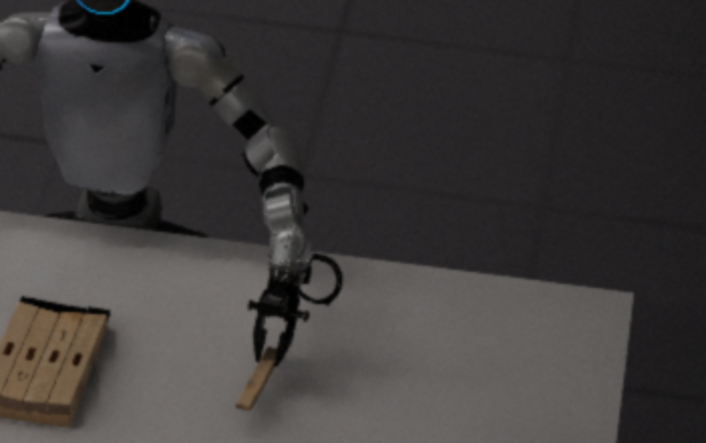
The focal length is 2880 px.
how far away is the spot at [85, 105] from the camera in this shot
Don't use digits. Fifteen feet
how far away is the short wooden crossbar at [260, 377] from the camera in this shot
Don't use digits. Fourteen feet
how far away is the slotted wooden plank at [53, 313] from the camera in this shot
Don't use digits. Fourteen feet
